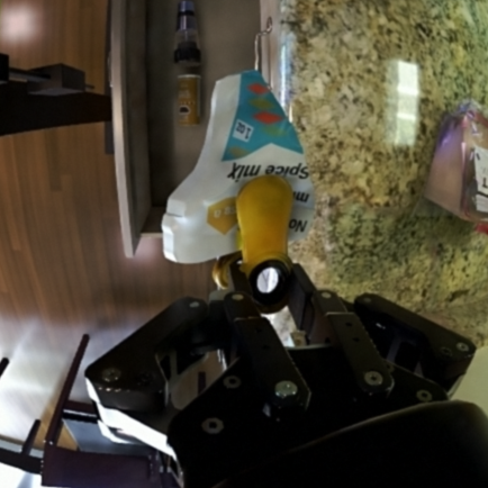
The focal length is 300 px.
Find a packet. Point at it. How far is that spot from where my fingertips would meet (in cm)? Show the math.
Where the fingertips would meet: at (263, 279), depth ≈ 16.7 cm
Packet: at (220, 197), depth ≈ 14.0 cm
Forward = object depth - fingertip depth = 14.0 - 16.7 = -2.7 cm
Right of the fingertips ≈ -2.6 cm
Down from the fingertips ≈ -4.4 cm
Straight-line distance = √(forward² + right² + down²) = √((-2.7)² + (-2.6)² + (-4.4)²) = 5.8 cm
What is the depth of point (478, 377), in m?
0.259
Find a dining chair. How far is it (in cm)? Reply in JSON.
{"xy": [130, 477], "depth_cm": 75.9}
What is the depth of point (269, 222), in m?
0.151
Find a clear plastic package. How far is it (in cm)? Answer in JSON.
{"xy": [466, 148], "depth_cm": 23.2}
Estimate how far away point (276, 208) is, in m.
0.150
